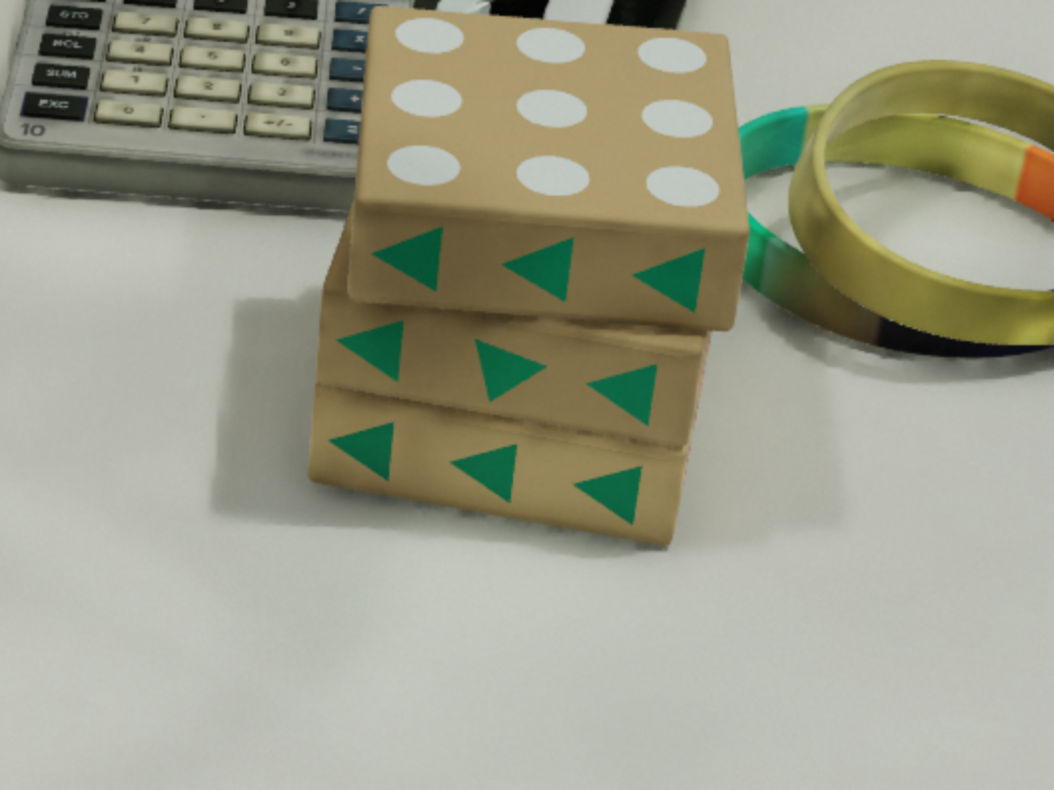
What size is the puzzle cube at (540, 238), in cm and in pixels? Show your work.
True size ≈ 7.7 cm
Edges: (492, 514), (578, 22)
Apparent size = √((578 - 492)² + (514 - 22)²) = 499 px
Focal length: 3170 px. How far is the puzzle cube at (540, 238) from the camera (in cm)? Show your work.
Depth = focal length · true size / apparent size = 3170 · 7.7 / 499 = 48.9 cm
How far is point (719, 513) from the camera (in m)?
0.483
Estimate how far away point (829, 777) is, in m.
0.436
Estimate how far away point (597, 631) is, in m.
0.459
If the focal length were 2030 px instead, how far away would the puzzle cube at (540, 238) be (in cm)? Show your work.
Depth = focal length · true size / apparent size = 2030 · 7.7 / 499 = 31.3 cm
